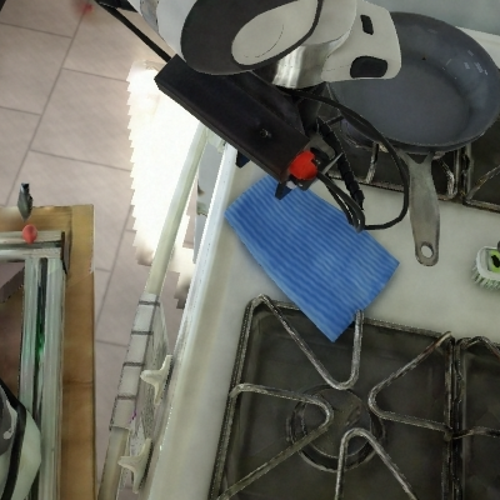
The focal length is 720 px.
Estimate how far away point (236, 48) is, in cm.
45.7
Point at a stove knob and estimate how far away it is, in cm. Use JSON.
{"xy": [154, 380], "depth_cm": 73.1}
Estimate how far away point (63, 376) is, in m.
0.79
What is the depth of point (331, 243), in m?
0.78
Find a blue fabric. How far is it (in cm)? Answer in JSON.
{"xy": [295, 243], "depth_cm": 77.7}
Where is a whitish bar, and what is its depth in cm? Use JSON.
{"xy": [186, 181], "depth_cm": 97.0}
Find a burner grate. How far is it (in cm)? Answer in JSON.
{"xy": [358, 315], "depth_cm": 70.8}
